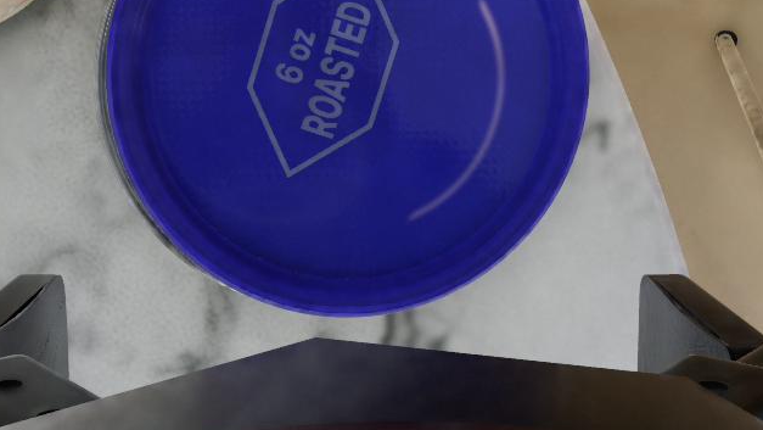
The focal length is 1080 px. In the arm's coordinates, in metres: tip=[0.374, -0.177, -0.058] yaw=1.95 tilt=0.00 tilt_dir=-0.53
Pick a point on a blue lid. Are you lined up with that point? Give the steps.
Blue lid: at (332, 121)
Spot straight below the gripper: (348, 277)
Gap right in the picture ≈ -0.003 m
Gap up in the picture ≈ 0.028 m
Picture right, in the arm's axes = (cos(yaw), sin(yaw)) = (cos(1.95), sin(1.95)) = (-0.370, 0.929)
Picture up, in the arm's axes = (-sin(yaw), cos(yaw)) = (-0.929, -0.370)
Move = gap right * picture right + gap up * picture up = -0.003 * (-0.370, 0.929) + 0.028 * (-0.929, -0.370) = (-0.025, -0.013) m
Goal = tip + move = (0.374, -0.177) + (-0.025, -0.013) = (0.349, -0.190) m
Length of the move = sqrt((-0.025)^2 + (-0.013)^2) = 0.028 m
Lined up (within 0.02 m)? 0.028 >= 0.02, so no
